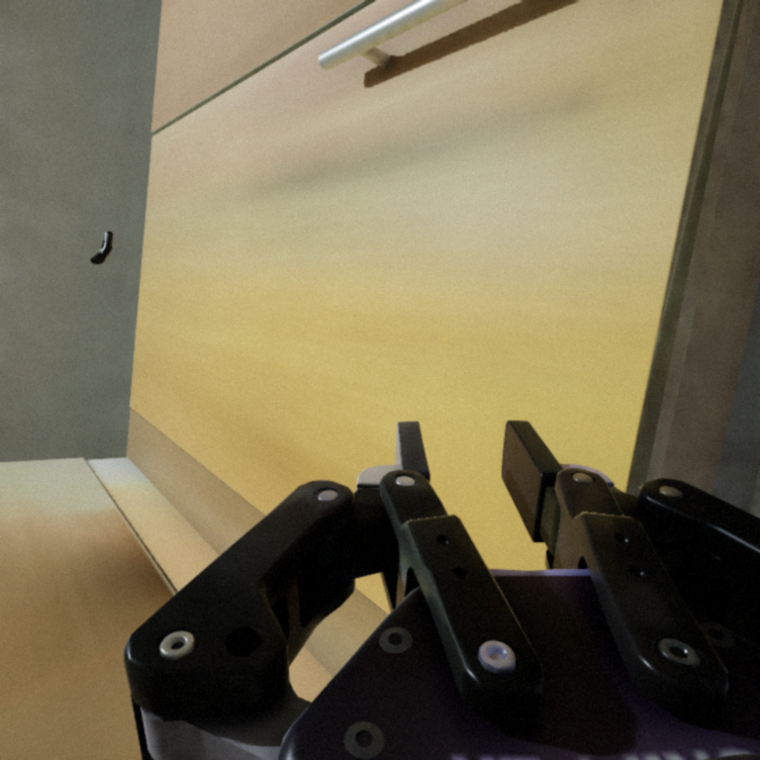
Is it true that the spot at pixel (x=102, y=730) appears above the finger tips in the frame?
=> no
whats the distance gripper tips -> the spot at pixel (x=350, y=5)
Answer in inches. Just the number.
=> 15.0
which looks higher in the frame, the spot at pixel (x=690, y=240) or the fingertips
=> the spot at pixel (x=690, y=240)
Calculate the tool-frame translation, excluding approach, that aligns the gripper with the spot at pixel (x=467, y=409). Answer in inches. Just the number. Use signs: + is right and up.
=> (1.0, -1.3)
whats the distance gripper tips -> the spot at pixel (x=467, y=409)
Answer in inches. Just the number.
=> 4.9
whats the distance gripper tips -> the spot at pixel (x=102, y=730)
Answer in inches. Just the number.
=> 11.9
